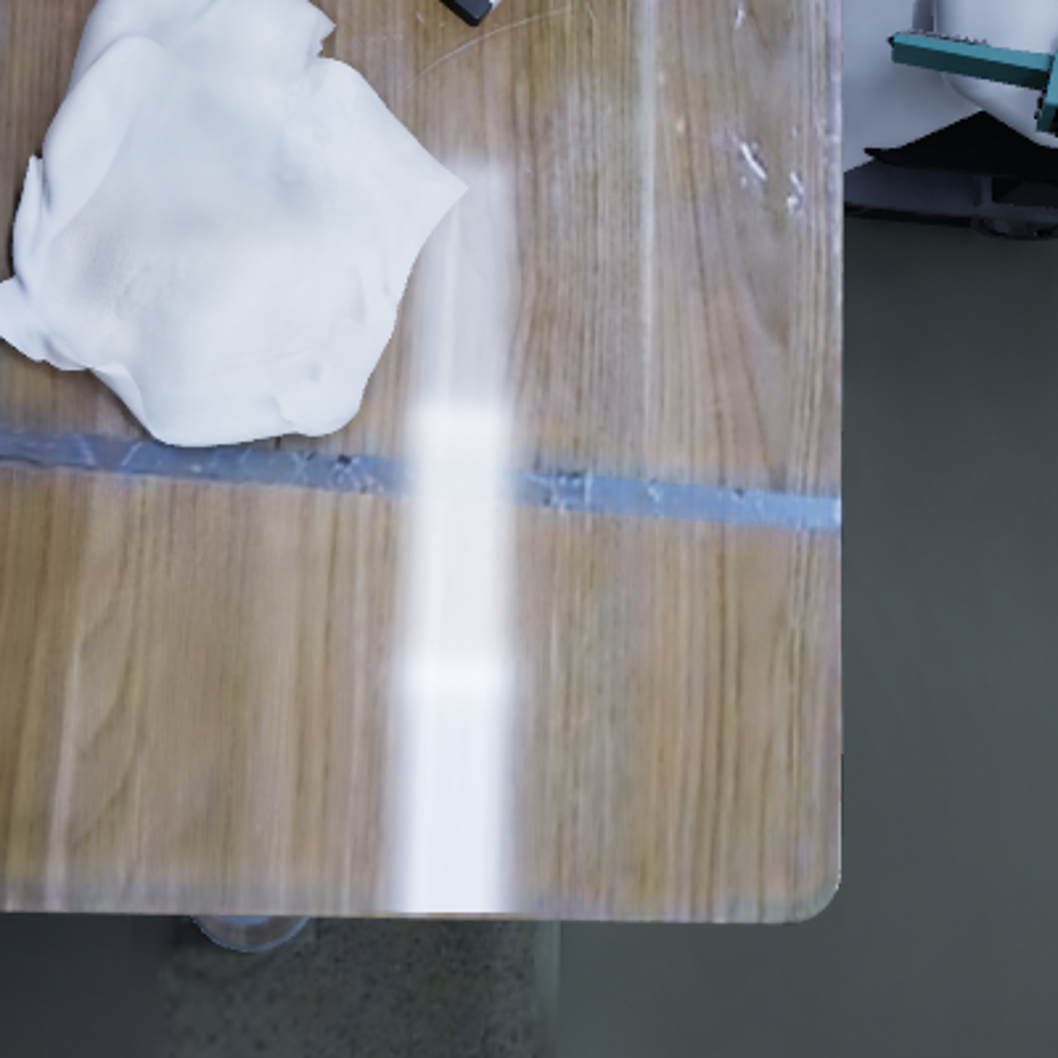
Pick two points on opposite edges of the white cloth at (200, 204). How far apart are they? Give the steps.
True size ≈ 18.8 cm
Edge pixels: (48, 129), (399, 302)
Size in pixels = √((399 - 48)² + (302 - 129)²) = 391 px
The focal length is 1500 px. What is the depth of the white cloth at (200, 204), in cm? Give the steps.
Distance from the camera = focal length · true size / size in pixels = 1500 · 18.8 / 391 = 72.1 cm
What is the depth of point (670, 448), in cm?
79.6
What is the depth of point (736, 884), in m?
0.771
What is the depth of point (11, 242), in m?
0.744
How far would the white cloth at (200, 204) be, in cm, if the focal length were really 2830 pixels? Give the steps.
Distance from the camera = focal length · true size / size in pixels = 2830 · 18.8 / 391 = 136.1 cm
